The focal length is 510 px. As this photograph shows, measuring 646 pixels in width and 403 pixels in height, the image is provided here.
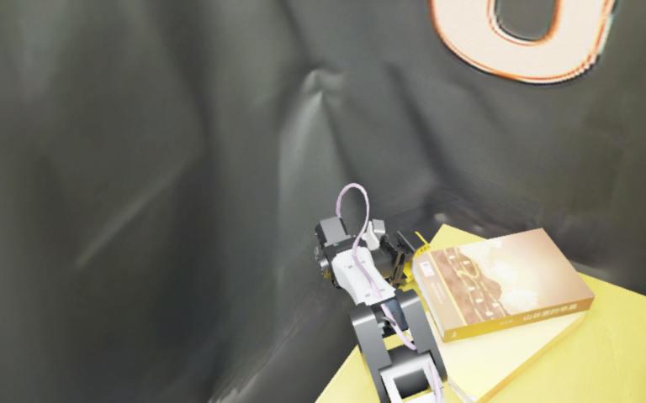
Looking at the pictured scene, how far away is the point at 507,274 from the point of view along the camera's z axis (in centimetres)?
90.8

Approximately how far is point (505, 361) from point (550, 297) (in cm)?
13.4

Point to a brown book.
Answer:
(540, 283)

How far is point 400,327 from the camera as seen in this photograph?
0.665m

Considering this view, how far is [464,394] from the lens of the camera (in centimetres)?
82.9

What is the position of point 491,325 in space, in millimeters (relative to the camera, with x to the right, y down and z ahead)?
(283, 208, 851)

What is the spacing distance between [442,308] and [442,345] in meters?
0.070

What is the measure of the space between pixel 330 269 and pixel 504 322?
0.306 m

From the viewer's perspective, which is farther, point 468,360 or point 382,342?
point 468,360

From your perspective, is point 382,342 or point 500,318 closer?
point 382,342

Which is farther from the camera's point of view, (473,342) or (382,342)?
(473,342)

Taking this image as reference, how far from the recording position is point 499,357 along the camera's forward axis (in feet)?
2.785

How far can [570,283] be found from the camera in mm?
881

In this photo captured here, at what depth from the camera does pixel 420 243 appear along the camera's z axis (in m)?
0.946

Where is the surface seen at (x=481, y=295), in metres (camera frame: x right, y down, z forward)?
(0.274, 0.163, 0.877)

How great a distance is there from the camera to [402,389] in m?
0.621

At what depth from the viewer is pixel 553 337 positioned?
0.858m

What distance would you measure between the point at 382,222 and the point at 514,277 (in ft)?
0.874
